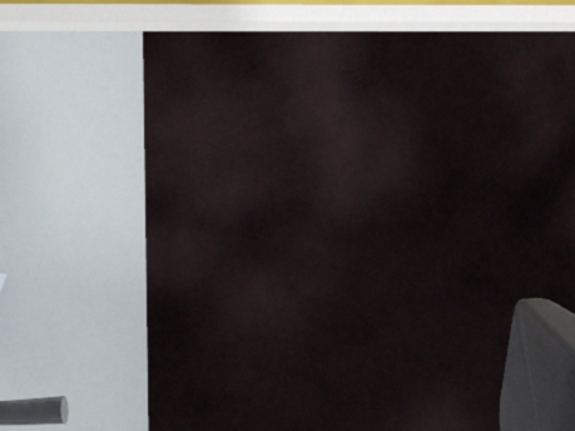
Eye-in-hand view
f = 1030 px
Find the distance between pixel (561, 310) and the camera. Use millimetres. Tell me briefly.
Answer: Estimated at 87 millimetres.
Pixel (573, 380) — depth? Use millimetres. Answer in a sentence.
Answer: I'd estimate 76 millimetres.
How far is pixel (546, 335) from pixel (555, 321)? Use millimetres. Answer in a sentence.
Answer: They're about 2 millimetres apart.
